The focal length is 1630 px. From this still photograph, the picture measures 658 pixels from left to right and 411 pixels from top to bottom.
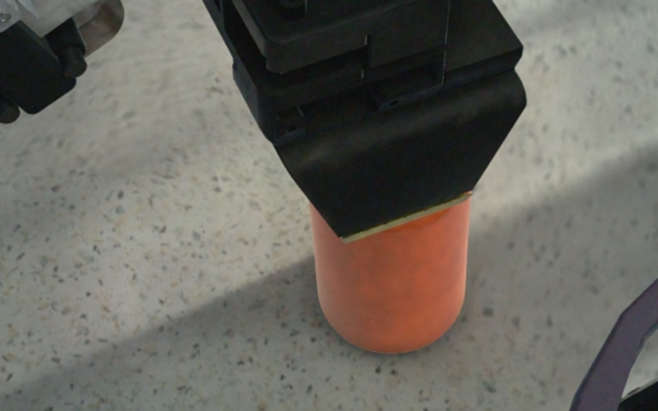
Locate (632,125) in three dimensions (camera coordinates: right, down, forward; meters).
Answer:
(0.114, -0.030, 0.609)

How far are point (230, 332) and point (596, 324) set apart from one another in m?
0.128

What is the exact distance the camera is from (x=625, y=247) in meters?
0.582

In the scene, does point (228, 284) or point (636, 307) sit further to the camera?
point (228, 284)

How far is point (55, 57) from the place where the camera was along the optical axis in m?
0.349

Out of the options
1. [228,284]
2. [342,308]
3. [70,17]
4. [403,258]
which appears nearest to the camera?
[70,17]

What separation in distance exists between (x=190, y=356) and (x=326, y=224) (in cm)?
9.2

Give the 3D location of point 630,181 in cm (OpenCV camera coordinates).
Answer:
(11.0, -0.9, 59.6)

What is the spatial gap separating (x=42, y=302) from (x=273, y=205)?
90mm

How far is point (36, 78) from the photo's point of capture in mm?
348

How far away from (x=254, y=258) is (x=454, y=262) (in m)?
0.090

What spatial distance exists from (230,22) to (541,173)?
263 mm

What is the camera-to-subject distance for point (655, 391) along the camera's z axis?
357mm

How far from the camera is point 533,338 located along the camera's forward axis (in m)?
0.565

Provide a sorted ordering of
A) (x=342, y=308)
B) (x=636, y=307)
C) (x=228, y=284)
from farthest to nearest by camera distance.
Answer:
(x=228, y=284) → (x=342, y=308) → (x=636, y=307)

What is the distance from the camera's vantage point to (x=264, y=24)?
13.53 inches

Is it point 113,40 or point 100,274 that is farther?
point 113,40

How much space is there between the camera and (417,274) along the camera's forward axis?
51.5 cm

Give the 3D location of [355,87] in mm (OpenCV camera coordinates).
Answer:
(6, -27, 370)

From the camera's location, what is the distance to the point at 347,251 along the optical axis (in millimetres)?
507

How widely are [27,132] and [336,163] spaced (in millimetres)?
278

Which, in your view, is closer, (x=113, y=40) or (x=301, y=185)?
(x=301, y=185)

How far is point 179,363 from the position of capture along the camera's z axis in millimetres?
566
